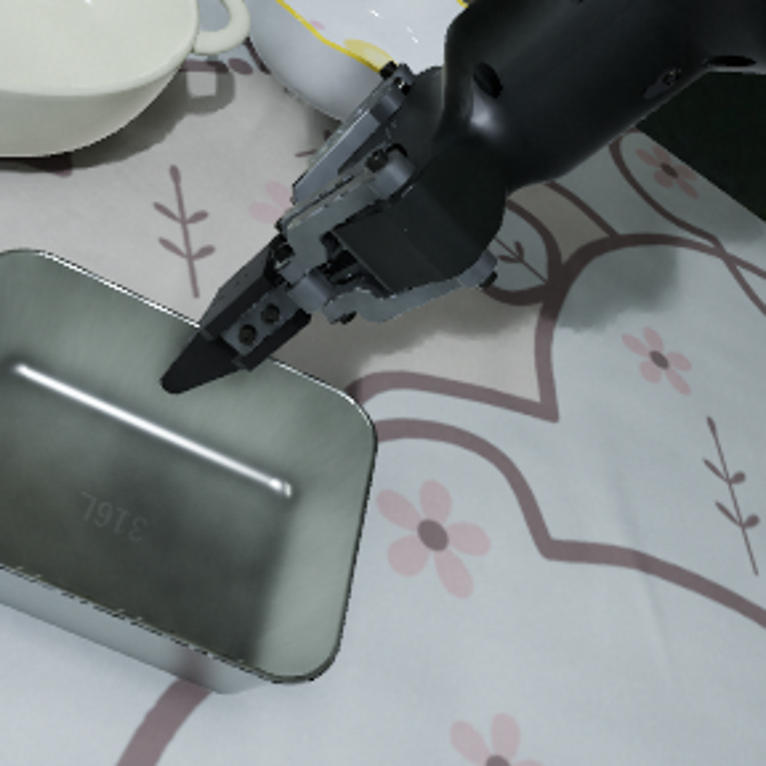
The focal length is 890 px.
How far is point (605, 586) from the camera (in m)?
0.34
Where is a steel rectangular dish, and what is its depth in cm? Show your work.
Pixel: (81, 474)
Endpoints: (61, 629), (189, 319)
Size in pixels = √((189 − 61)² + (629 − 319)²) = 335 px
Real size ≈ 10.1 cm
Distance from the camera = focal length × real size ÷ size in pixels = 890 × 10.1 ÷ 335 = 26.8 cm
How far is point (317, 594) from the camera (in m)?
0.25
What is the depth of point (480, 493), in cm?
34.8
